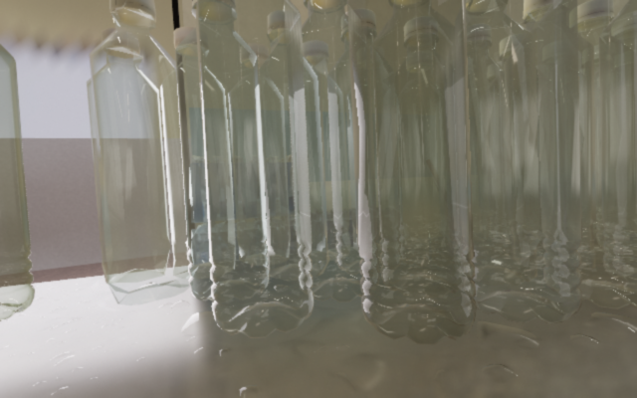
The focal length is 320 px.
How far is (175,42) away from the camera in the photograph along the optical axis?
0.931 feet

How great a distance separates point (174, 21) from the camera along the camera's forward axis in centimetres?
119.6

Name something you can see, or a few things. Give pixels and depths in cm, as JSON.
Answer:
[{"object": "bottle", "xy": [245, 45], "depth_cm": 15.2}]

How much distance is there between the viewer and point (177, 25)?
1200mm

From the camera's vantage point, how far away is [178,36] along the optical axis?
281 mm

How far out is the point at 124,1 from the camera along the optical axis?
22.1 centimetres

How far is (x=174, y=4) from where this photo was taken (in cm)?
119.6

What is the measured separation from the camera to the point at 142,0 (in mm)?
227
